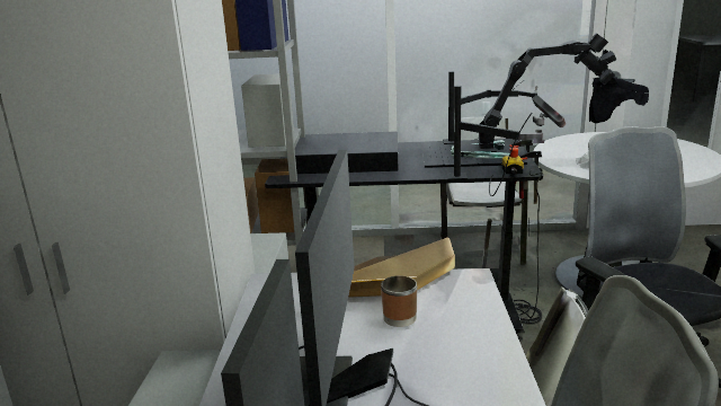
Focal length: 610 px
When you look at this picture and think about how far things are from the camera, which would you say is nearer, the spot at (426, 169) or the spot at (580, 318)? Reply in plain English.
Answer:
The closer one is the spot at (580, 318).
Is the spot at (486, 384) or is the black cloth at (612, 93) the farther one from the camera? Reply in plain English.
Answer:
The black cloth at (612, 93) is further.
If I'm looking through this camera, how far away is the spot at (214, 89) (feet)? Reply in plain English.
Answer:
About 5.5 ft from the camera.
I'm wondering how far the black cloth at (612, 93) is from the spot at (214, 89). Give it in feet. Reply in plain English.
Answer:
It's about 6.1 ft.
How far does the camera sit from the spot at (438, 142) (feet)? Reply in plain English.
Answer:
Roughly 10.2 ft.
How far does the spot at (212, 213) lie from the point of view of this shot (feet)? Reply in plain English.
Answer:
Close to 5.3 ft.
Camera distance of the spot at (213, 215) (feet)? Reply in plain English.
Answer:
It's 5.3 ft away.
